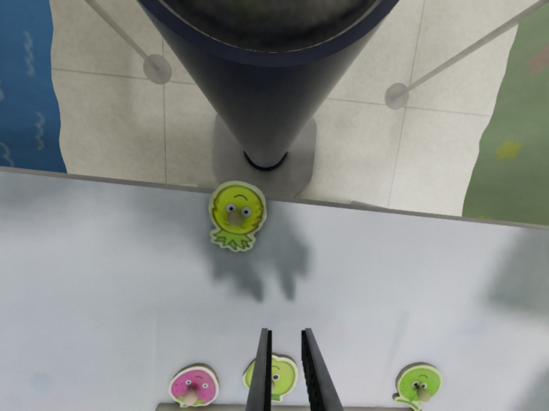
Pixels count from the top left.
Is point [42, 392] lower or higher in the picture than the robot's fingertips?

Lower

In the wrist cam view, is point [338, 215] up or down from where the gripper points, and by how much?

0.092 metres up

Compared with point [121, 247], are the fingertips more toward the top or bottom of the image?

Bottom

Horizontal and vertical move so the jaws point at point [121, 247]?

0.144 metres to the left / 0.064 metres up

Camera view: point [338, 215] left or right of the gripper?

Right

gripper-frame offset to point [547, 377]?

0.316 metres to the right / 0.103 metres down / 0.079 metres forward

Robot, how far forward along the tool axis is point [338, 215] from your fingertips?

0.033 metres

